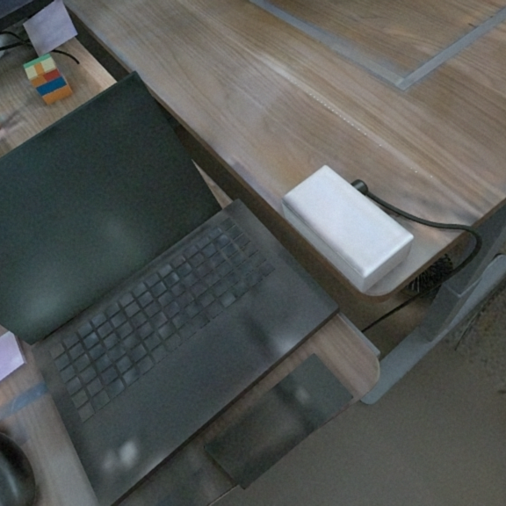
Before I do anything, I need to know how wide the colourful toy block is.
~5.5 cm
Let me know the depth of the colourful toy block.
~74.9 cm
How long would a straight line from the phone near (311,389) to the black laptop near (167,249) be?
~26.1 cm
